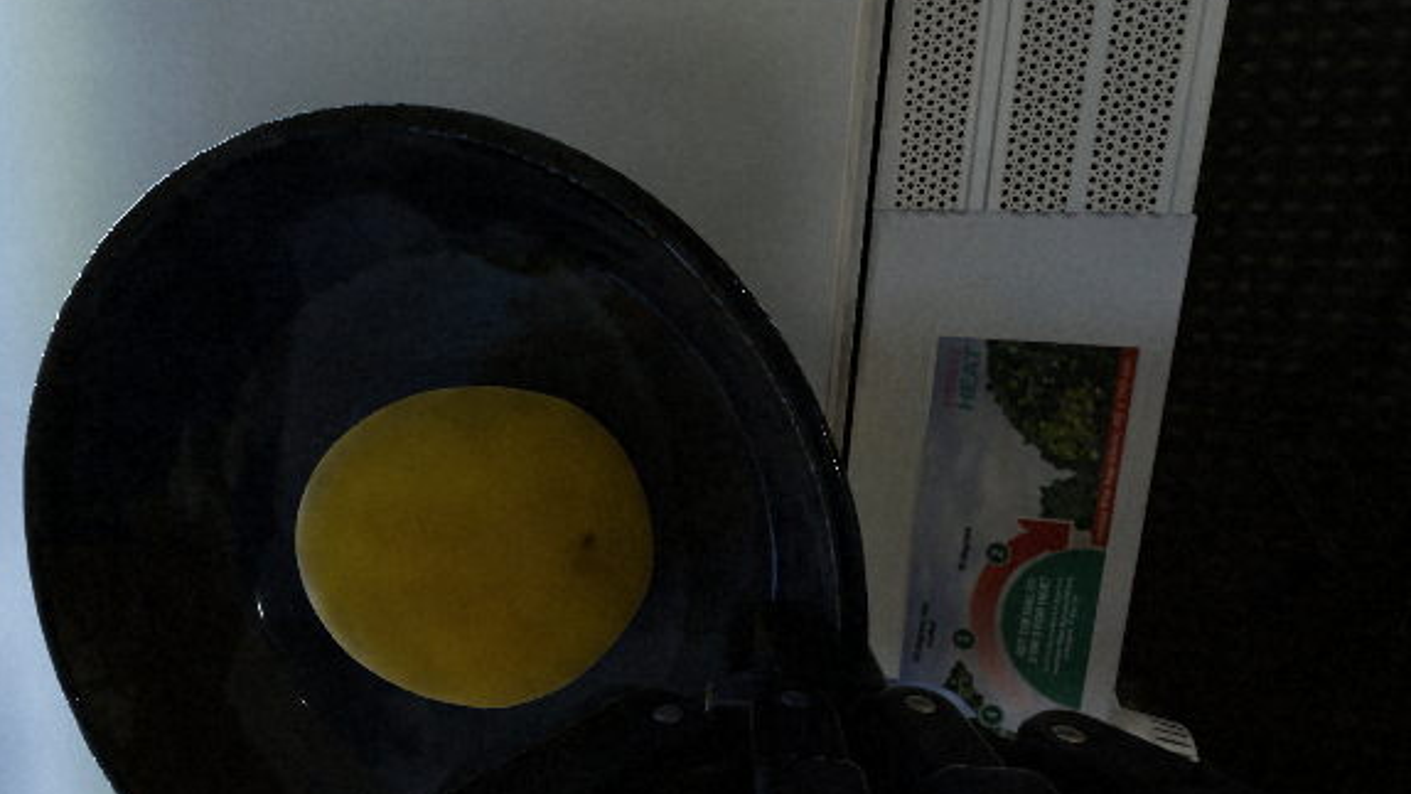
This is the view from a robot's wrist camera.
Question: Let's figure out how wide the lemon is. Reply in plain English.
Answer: Just about 7.2 centimeters.

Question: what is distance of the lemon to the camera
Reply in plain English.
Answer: Its depth is about 15.3 centimeters.

